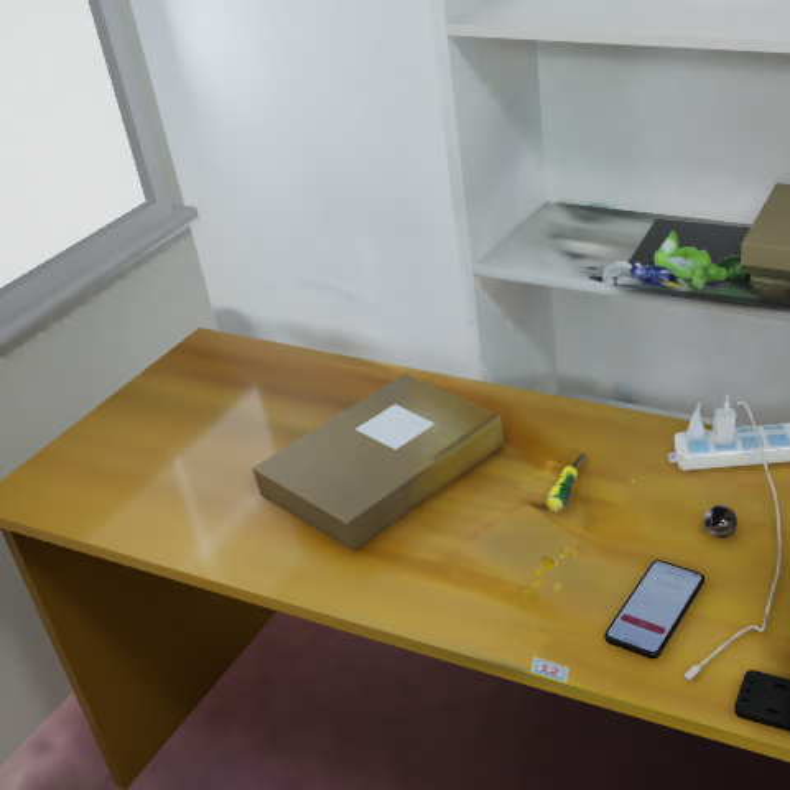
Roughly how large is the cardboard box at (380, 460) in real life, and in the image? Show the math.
Real size ≈ 34.7 cm
Edges: (294, 515), (473, 403)
Size in the image = √((473 − 294)² + (515 − 403)²) = 211 px
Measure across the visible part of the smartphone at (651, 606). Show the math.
Real size ≈ 7.9 cm
Edges: (631, 594), (679, 623)
Size in the image = √((679 − 631)² + (623 − 594)²) = 56 px
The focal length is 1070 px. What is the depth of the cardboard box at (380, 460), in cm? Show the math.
Depth = focal length × real size / size in the image = 1070 × 34.7 / 211 = 176.0 cm
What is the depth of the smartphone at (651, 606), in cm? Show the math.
Depth = focal length × real size / size in the image = 1070 × 7.9 / 56 = 150.9 cm
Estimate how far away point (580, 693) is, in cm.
135.8
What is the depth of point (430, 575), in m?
1.542
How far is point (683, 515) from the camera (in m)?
1.610
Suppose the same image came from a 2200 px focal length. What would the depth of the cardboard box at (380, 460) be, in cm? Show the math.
Depth = focal length × real size / size in the image = 2200 × 34.7 / 211 = 361.8 cm
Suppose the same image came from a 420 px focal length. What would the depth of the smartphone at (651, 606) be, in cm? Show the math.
Depth = focal length × real size / size in the image = 420 × 7.9 / 56 = 59.2 cm
